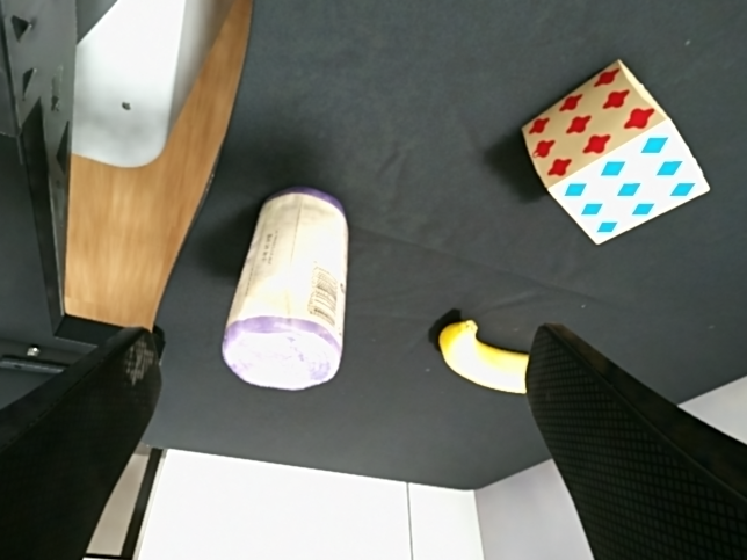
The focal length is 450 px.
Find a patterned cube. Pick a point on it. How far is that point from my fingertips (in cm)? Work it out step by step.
Where the fingertips would meet: at (341, 357), depth ≈ 12.4 cm
Patterned cube: at (626, 155), depth ≈ 21.0 cm
Forward = object depth − fingertip depth = 21.0 − 12.4 = 8.6 cm
Right of the fingertips ≈ 13.0 cm
Down from the fingertips ≈ -7.3 cm
Distance = √(forward² + right² + down²) = √(8.6² + 13.0² + (-7.3)²) = 17.2 cm
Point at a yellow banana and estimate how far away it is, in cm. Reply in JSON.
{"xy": [499, 363], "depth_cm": 42.7}
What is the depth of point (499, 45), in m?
0.228
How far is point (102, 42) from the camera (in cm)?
34.3
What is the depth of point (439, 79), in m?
0.242
